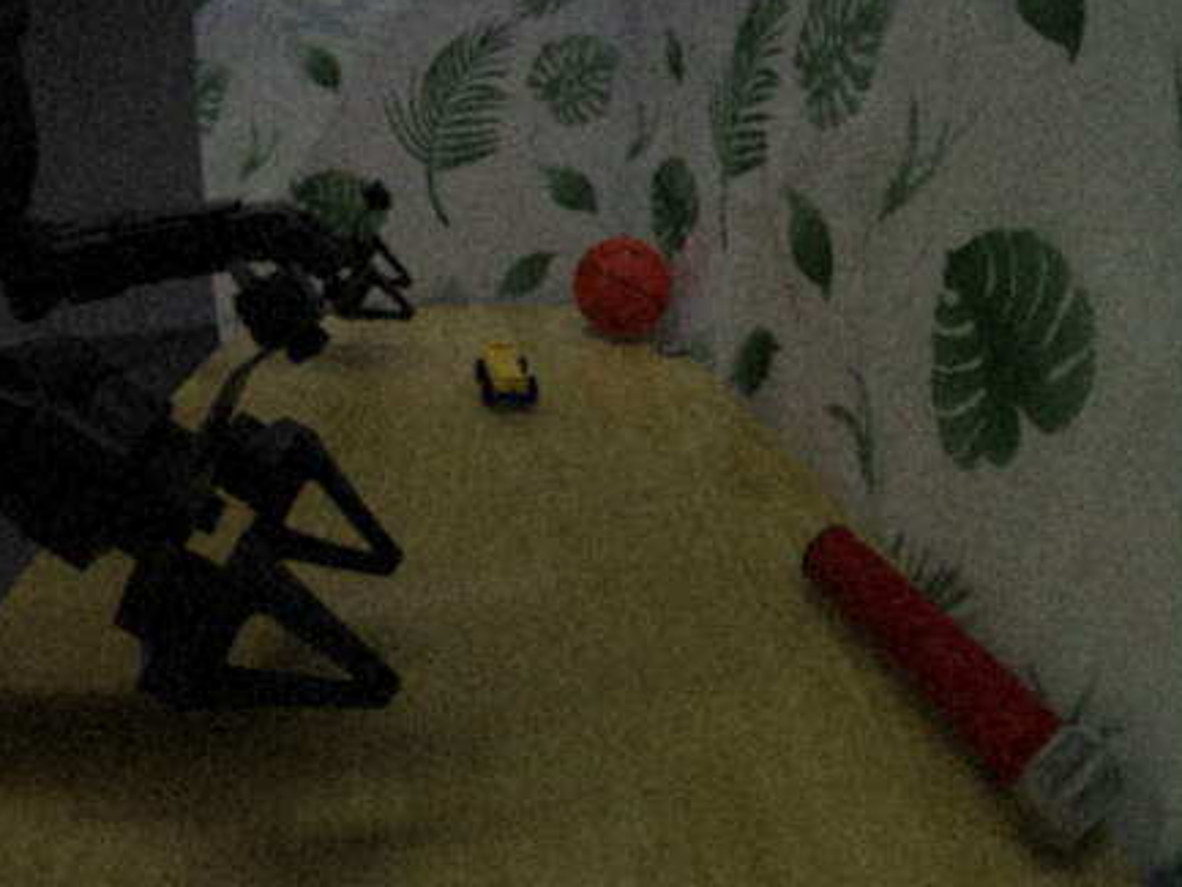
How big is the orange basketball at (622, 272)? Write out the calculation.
Actual span ~ 12.5 cm
Endpoints: (622, 237), (622, 335)
Span in the image = 335 - 237 = 98 px
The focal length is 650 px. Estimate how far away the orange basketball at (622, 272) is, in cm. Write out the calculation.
Depth = focal length * actual span / span in the image = 650 * 12.5 / 98 = 82.9 cm
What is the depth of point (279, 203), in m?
0.660
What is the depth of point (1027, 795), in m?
0.196
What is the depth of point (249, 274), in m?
0.215
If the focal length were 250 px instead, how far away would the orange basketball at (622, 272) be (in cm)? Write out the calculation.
Depth = focal length * actual span / span in the image = 250 * 12.5 / 98 = 31.9 cm
